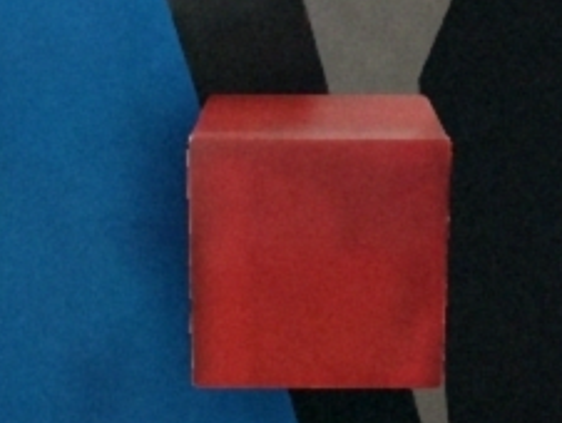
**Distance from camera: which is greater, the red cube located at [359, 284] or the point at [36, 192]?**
the point at [36, 192]

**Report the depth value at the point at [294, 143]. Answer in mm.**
138 mm

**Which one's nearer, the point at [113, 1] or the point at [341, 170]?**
the point at [341, 170]

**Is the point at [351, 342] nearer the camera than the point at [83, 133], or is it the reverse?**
the point at [351, 342]

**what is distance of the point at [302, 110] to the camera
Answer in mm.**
155 mm

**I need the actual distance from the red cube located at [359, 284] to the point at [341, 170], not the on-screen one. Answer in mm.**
14 mm

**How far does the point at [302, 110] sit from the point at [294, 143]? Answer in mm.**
17 mm

